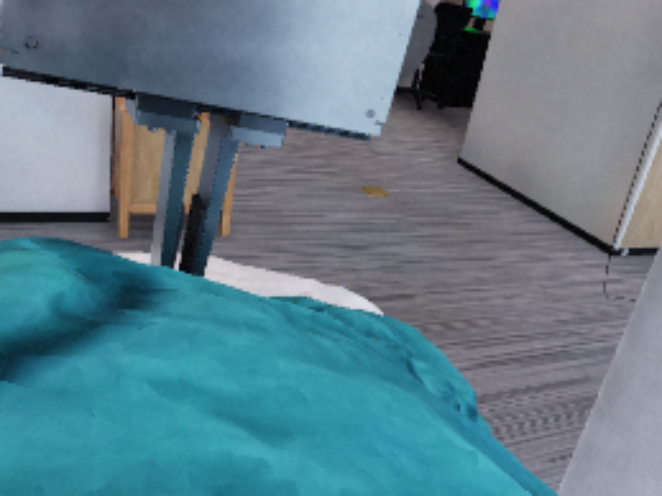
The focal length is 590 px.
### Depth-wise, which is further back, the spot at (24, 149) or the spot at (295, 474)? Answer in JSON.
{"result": "spot at (24, 149)"}

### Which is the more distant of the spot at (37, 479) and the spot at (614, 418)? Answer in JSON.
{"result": "spot at (614, 418)"}

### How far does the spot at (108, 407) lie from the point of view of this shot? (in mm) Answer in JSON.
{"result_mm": 145}

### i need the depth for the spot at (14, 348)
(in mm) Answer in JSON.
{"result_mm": 166}

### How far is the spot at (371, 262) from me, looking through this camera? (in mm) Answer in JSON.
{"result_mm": 2222}

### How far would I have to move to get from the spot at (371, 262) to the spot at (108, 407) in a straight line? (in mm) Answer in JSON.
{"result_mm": 2088}

